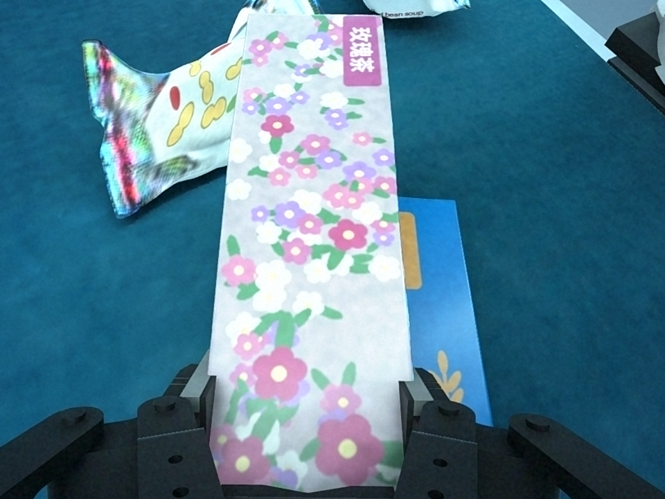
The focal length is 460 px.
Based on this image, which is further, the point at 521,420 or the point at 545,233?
the point at 545,233

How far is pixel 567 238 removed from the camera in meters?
0.321

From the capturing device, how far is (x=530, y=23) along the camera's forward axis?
0.422m

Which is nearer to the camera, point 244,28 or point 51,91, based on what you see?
point 244,28

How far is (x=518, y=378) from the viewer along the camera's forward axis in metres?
0.274

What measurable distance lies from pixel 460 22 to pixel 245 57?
30.1 cm

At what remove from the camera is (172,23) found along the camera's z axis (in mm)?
392

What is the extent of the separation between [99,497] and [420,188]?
27.7 centimetres

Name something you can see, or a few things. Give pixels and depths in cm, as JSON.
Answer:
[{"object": "pink floral box", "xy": [319, 222], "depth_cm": 15.0}]

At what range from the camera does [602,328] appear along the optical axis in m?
0.293

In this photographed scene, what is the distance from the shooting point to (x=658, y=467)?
258 mm

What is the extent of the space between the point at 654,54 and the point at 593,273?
21.2cm

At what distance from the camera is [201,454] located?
0.261ft

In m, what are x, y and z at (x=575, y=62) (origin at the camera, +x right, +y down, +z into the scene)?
(0.205, -0.159, 0.402)

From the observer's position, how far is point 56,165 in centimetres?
31.9

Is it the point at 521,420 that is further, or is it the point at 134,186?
the point at 134,186

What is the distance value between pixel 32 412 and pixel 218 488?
0.233 metres

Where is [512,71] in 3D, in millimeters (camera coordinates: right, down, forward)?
(149, -148, 392)
